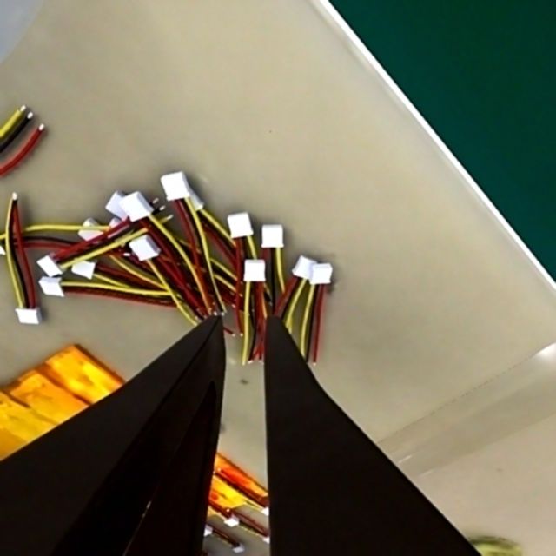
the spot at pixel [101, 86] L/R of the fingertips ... Left
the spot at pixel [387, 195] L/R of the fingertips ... Right
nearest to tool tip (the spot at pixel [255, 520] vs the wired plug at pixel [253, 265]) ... The wired plug at pixel [253, 265]
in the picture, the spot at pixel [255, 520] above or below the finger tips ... Below
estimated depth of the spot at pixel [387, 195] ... 10.6 cm
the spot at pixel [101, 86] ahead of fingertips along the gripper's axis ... 4.0 cm
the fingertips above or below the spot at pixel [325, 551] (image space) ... Above
